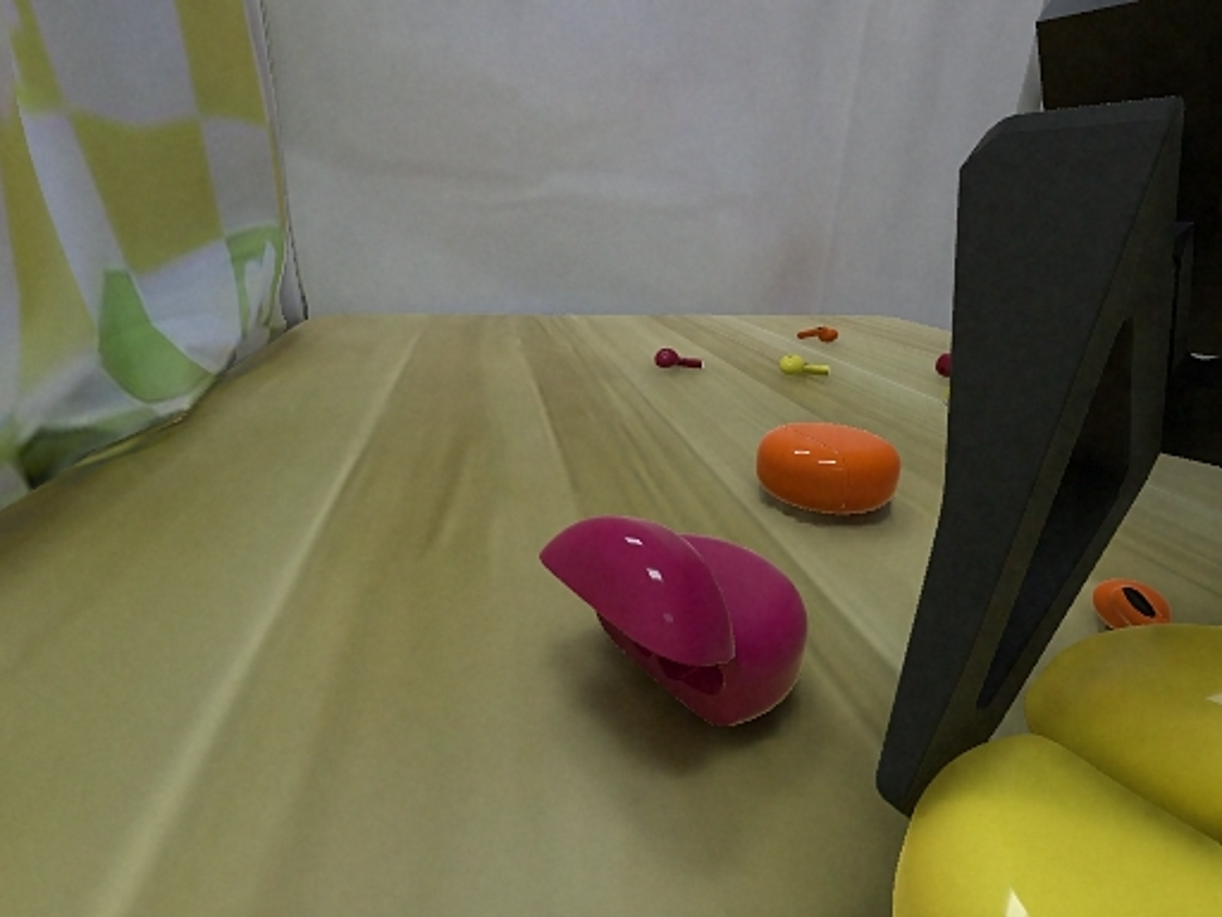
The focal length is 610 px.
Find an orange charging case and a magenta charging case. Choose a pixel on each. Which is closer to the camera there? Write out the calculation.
Orange charging case: at (848, 454), depth ≈ 20.0 cm
Magenta charging case: at (724, 655), depth ≈ 10.3 cm
Compare the depths: 10.3 < 20.0
Closer: magenta charging case
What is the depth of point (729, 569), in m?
0.130
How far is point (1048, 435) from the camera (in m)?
0.061
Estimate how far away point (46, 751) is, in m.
0.110
